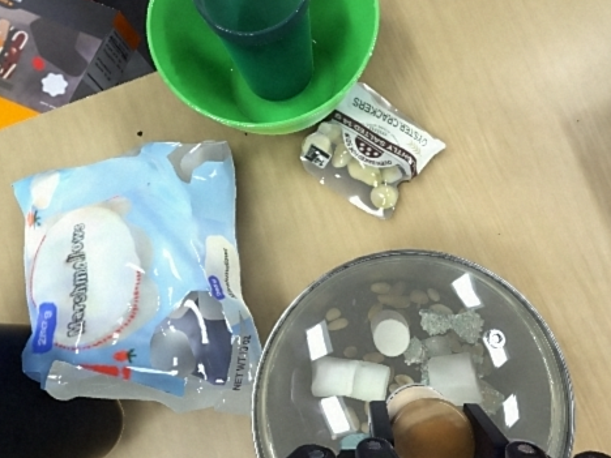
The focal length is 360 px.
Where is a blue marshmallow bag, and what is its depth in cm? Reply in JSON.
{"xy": [99, 294], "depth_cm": 21.0}
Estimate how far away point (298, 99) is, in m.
0.303
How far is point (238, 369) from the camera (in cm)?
22.5
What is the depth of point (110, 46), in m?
0.490
